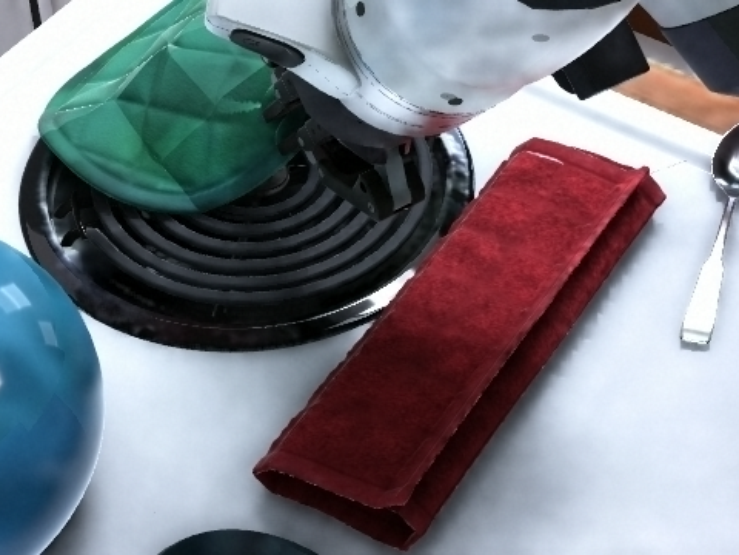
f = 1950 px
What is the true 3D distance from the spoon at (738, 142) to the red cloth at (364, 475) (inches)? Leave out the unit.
12.3
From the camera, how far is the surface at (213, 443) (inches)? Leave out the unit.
36.6
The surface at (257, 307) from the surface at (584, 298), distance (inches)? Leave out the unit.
6.6
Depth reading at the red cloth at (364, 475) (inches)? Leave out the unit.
34.5
